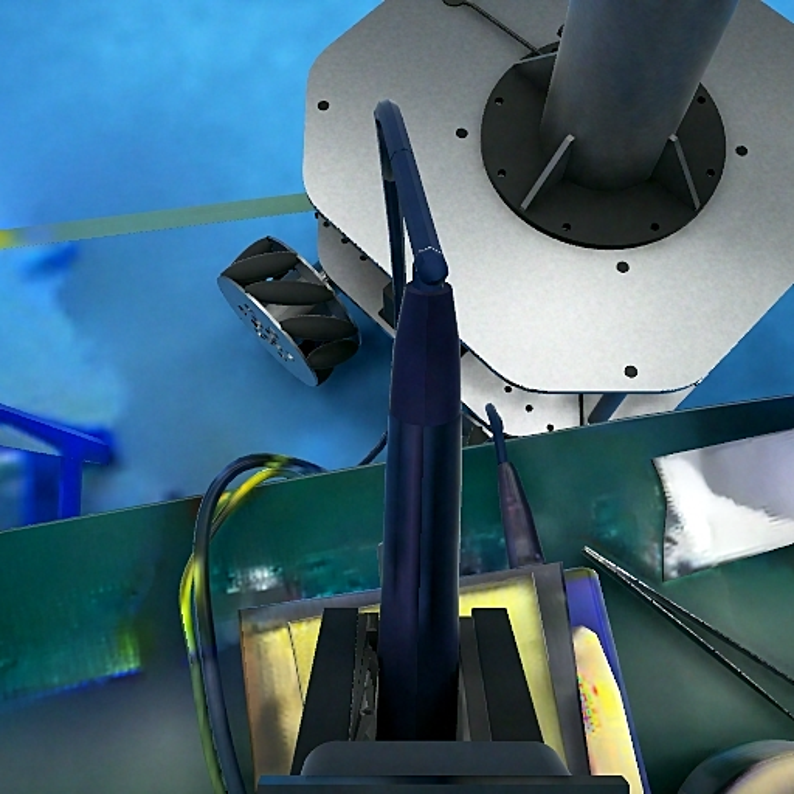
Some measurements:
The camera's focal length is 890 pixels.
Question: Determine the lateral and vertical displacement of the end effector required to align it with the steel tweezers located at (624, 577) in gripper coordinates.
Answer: 8.9 centimetres right, then 7.7 centimetres down

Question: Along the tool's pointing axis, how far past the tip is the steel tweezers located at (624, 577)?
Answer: Roughly 17.5 centimetres

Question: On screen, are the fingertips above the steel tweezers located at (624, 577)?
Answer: No

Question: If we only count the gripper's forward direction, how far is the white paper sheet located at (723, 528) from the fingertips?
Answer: Roughly 18.7 centimetres

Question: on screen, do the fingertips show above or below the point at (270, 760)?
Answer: Above

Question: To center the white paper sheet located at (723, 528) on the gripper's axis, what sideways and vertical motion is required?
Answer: 13.1 centimetres right, then 6.1 centimetres down

